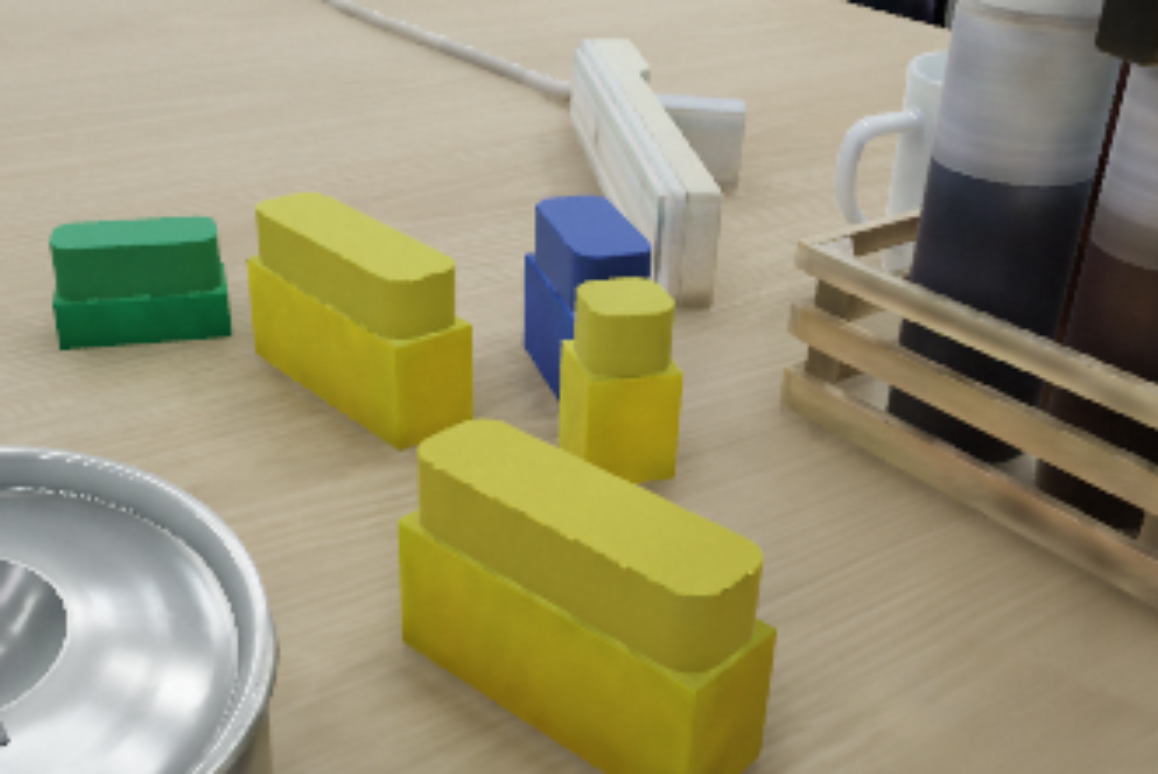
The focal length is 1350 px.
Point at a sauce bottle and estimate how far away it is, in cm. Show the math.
Position in the image: (981, 246)
Edges: (930, 149), (1092, 182)
Apparent span = sqrt((1092 - 930)^2 + (182 - 149)^2) = 165 px
True span ≈ 4.8 cm
Distance = focal length * true span / apparent span = 1350 * 4.8 / 165 = 39.3 cm
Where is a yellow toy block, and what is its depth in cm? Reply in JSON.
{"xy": [393, 327], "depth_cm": 42.8}
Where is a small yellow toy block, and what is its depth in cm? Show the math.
Position in the image: (645, 390)
Edges: (559, 379), (682, 379)
Apparent span = 682 - 559 = 123 px
True span ≈ 4.1 cm
Distance = focal length * true span / apparent span = 1350 * 4.1 / 123 = 45.0 cm
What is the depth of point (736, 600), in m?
0.286
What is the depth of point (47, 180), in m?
0.663
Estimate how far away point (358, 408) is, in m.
0.456
